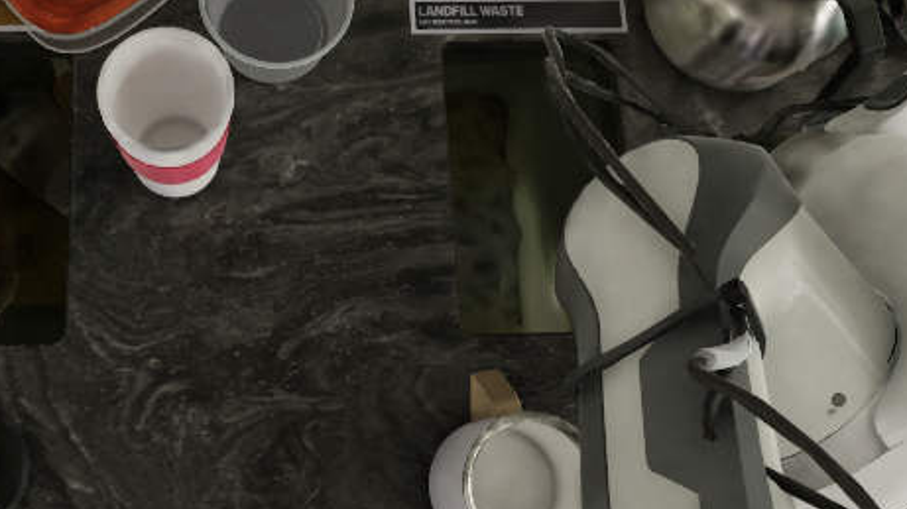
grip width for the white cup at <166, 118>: 3.3 inches.
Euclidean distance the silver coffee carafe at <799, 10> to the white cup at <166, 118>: 18.8 inches.
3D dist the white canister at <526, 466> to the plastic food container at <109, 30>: 17.6 inches.
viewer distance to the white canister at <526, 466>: 32.9 inches.
